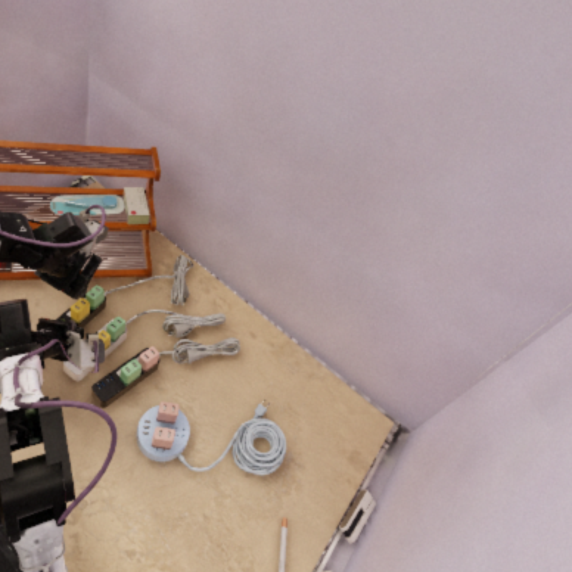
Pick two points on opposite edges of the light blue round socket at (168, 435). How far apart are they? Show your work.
Physical size ≈ 10.8 cm
Edge pixels: (137, 429), (188, 439)
Apparent size = √((188 − 137)² + (439 − 429)²) = 52 px
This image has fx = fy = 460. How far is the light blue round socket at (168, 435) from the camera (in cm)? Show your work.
Distance = focal length × physical size / apparent size = 460 × 10.8 / 52 = 95.5 cm
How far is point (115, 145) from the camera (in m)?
1.33
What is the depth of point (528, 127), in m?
0.68
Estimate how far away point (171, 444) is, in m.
0.91
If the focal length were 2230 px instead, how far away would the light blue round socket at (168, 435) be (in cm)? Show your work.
Distance = focal length × physical size / apparent size = 2230 × 10.8 / 52 = 463.2 cm
